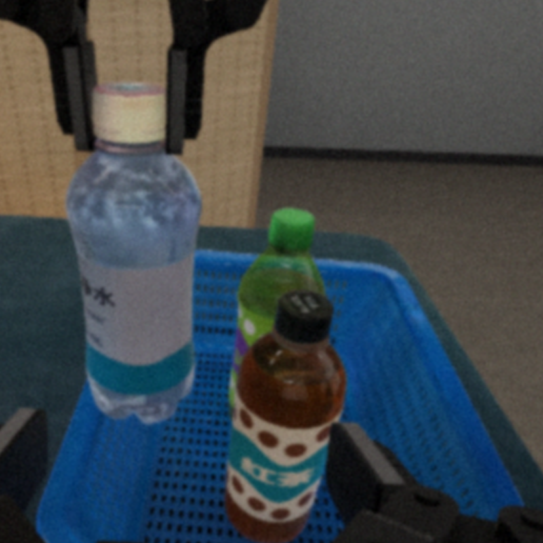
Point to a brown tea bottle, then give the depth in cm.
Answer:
(271,425), 26.5 cm

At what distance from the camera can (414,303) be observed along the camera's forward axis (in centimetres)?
45.9

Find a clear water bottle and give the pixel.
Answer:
(145,307)

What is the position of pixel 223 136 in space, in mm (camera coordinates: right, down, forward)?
(-151, -351, 1338)

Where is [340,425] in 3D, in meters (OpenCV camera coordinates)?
(0.018, 0.045, 0.138)

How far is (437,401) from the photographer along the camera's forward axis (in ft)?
1.190

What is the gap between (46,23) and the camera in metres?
0.165

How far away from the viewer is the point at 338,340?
0.537 meters

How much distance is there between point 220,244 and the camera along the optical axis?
2.454 feet

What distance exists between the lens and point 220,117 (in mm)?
1304

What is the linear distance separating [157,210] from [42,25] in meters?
0.074

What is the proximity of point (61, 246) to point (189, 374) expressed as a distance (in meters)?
0.525

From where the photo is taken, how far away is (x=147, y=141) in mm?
188

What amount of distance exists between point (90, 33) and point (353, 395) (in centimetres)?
91.3

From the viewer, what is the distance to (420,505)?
9.9 centimetres
